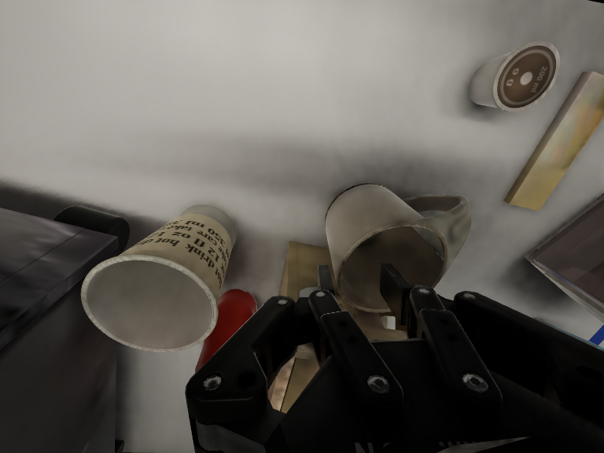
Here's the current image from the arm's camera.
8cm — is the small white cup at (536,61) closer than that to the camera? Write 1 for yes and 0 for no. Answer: 0
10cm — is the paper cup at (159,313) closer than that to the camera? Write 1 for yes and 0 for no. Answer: 0
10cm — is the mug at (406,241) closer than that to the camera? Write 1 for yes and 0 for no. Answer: 0
